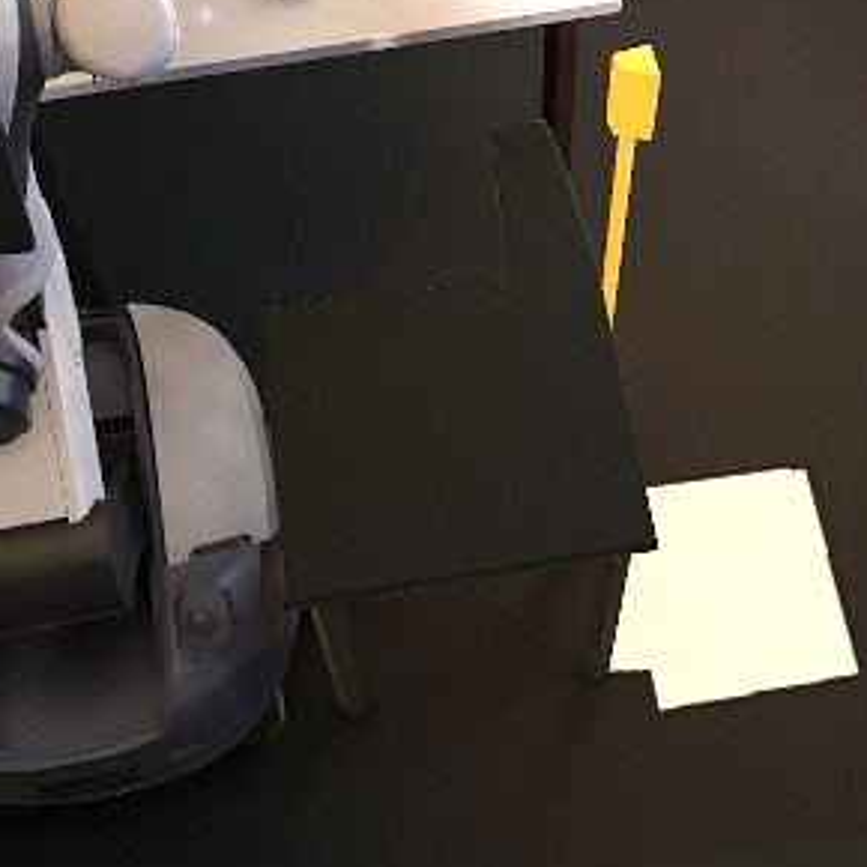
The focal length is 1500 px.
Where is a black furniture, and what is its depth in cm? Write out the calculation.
Position in the image: (384, 399)
Opposite edges: (275, 461), (624, 385)
Size in pixels = sqrt((624 - 275)^2 + (461 - 385)^2) = 357 px
Real size: about 45.0 cm
Depth = focal length * real size / size in pixels = 1500 * 45.0 / 357 = 189.1 cm
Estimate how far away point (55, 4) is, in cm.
151.8
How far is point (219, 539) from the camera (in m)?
2.06
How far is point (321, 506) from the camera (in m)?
1.82
